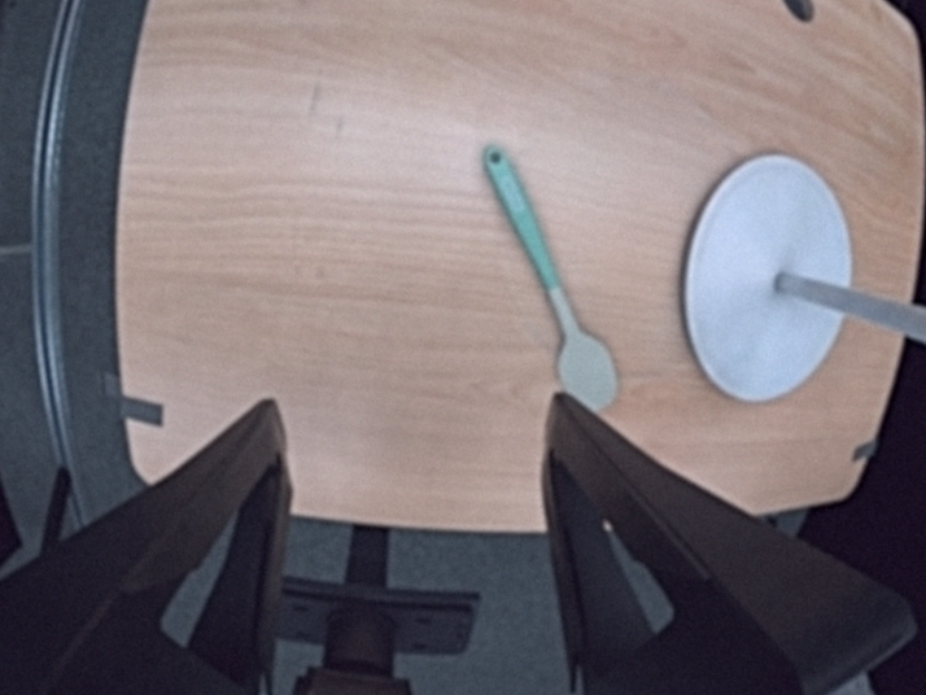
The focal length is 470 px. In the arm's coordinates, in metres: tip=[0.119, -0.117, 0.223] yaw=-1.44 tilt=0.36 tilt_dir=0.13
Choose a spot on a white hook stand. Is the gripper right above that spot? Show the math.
White hook stand: at (780, 301)
Spot straight below the gripper: (410, 281)
Gap right in the image ≈ 0.305 m
Gap up in the image ≈ -0.016 m
Image right, in the arm's axes = (cos(yaw), sin(yaw)) = (cos(-1.44), sin(-1.44)) = (0.130, -0.991)
Image up, in the arm's axes = (-sin(yaw), cos(yaw)) = (0.991, 0.130)
Move = gap right · image right + gap up · image up = 0.305 · (0.130, -0.991) + (-0.016) · (0.991, 0.130) = (0.024, -0.304) m
New position = tip + move = (0.119, -0.117) + (0.024, -0.304) = (0.143, -0.421) m
Length of the move = √(0.024² + (-0.304)²) = 0.305 m
Lined up (within 0.02 m)? 0.305 ≥ 0.02, so no
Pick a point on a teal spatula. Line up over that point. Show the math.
Teal spatula: at (581, 363)
Spot straight below the gripper: (410, 281)
Gap right in the image ≈ 0.121 m
Gap up in the image ≈ -0.061 m
Image right, in the arm's axes = (cos(yaw), sin(yaw)) = (cos(-1.44), sin(-1.44)) = (0.130, -0.991)
Image up, in the arm's axes = (-sin(yaw), cos(yaw)) = (0.991, 0.130)
Move = gap right · image right + gap up · image up = 0.121 · (0.130, -0.991) + (-0.061) · (0.991, 0.130) = (-0.045, -0.128) m
New position = tip + move = (0.119, -0.117) + (-0.045, -0.128) = (0.074, -0.245) m
Length of the move = √((-0.045)² + (-0.128)²) = 0.136 m
Lined up before moving (within 0.02 m)? 0.136 ≥ 0.02, so no
